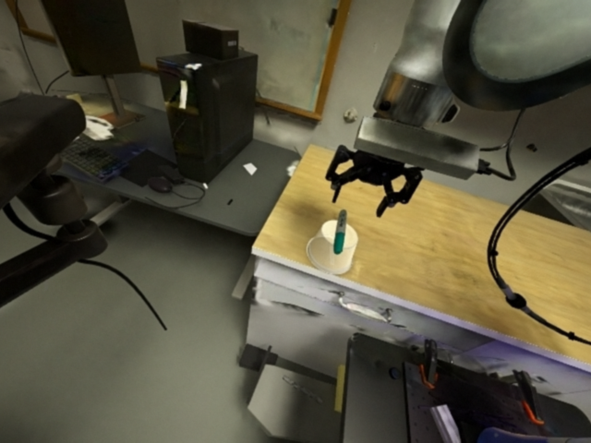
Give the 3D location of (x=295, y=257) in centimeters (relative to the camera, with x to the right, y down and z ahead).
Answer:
(0.2, 8.5, 50.0)

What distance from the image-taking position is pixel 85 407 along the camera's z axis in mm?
884

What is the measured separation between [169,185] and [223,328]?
0.83 metres

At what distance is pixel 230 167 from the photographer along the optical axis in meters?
1.04

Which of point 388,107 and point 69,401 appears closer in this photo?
point 388,107

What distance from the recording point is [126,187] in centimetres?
81.1

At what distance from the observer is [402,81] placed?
24.9 centimetres

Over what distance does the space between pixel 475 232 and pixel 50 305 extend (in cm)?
195.9

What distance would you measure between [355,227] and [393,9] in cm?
94.5

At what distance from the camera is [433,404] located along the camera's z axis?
0.47 m

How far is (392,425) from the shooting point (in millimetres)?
444

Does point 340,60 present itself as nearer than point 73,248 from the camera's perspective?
No

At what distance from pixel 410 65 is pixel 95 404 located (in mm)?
1500

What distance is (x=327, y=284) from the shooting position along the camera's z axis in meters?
0.56

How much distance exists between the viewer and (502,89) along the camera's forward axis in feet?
0.48

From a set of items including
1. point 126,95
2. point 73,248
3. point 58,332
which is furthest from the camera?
point 126,95

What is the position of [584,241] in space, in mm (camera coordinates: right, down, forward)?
(1128, 77, 826)

